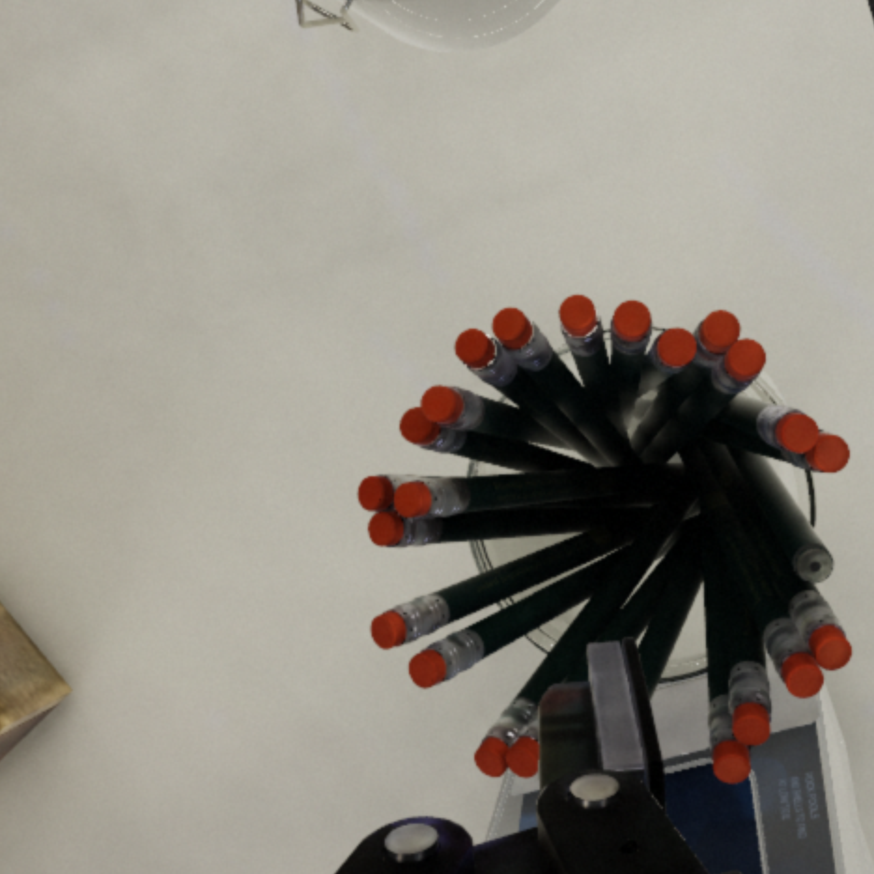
Q1. Check the distance from my fingertips to the pencil at pixel [794, 521]. Give it in centimeters. Number only.
A1. 6.6

Q2. How much reach is still needed along the approach axis to get level with the spot at pixel [662, 30] in centimeters? Number only.
A2. 24.2

Q3. With respect to the gripper, is the spot at pixel [460, 144] located on the left or on the right?
A3. left

Q4. if the hand moves 10 cm straight ahead, does it still fall short of the spot at pixel [460, 144]
A4. yes

